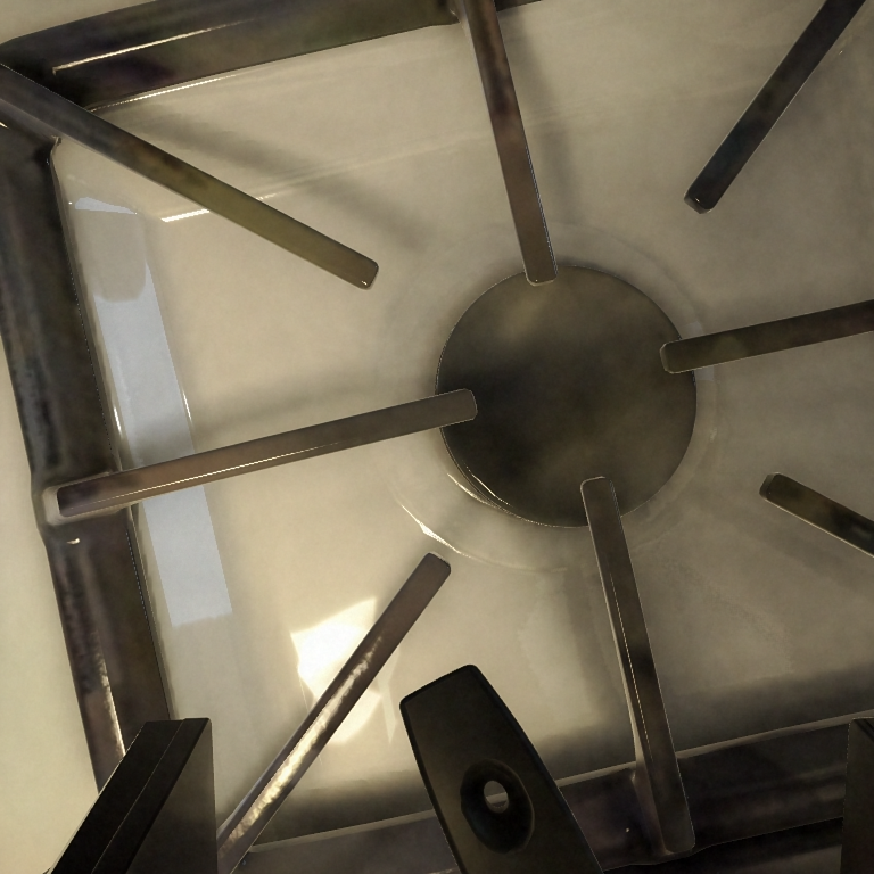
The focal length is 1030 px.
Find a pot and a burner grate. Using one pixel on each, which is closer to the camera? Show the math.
Pot: at (533, 840), depth: about 17.5 cm
Burner grate: at (142, 39), depth: about 25.5 cm
Comparison: 17.5 < 25.5
Closer to the camera: pot
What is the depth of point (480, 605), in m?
0.28
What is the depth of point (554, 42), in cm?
27.0
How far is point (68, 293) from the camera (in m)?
0.26
